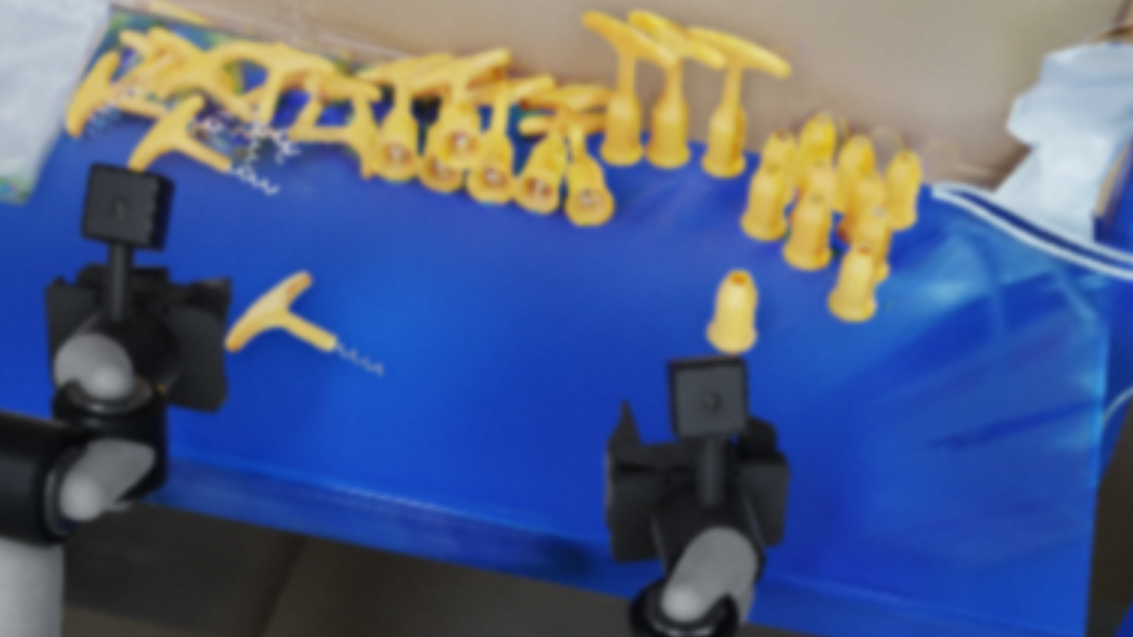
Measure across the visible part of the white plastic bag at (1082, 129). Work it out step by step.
Actual span ~ 8.6 cm
Edges: (1014, 99), (1123, 148)
Span in the image = sqrt((1123 - 1014)**2 + (148 - 99)**2) = 120 px
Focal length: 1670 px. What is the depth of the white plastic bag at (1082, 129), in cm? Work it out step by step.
Depth = focal length * actual span / span in the image = 1670 * 8.6 / 120 = 119.7 cm
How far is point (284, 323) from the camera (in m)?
1.121
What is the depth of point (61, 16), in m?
1.283
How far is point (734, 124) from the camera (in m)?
1.231
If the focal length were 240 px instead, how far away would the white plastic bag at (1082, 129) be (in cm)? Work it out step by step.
Depth = focal length * actual span / span in the image = 240 * 8.6 / 120 = 17.2 cm
